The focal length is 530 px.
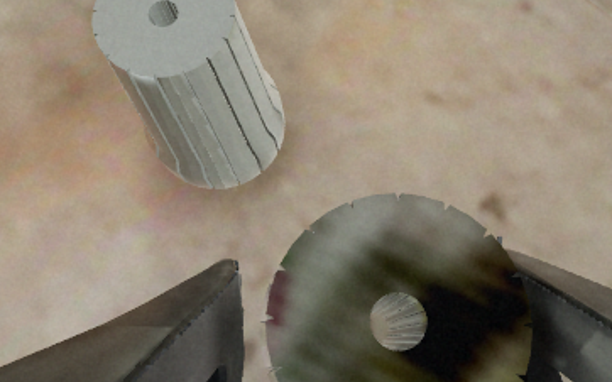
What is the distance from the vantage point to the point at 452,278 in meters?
0.064

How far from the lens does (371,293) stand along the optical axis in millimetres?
64

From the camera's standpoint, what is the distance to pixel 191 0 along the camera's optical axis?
0.094 m

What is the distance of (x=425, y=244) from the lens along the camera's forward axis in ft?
0.215

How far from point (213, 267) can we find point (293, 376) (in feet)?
0.084

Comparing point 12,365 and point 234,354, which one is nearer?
point 12,365

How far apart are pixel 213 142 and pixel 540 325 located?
73 mm

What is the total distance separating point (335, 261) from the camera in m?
0.066

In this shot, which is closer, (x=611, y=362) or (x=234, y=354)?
(x=611, y=362)

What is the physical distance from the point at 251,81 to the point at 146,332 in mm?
65

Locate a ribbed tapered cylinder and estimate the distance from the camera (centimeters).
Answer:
(315, 301), 6.4 centimeters

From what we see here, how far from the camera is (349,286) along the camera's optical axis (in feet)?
0.212

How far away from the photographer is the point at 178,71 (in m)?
0.090

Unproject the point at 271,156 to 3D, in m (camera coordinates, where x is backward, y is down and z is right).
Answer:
(-0.131, -0.008, -0.008)

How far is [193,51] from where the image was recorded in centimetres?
9.1

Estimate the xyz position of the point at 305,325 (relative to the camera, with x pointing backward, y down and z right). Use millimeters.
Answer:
(-64, 17, 0)

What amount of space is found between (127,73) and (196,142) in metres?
0.023
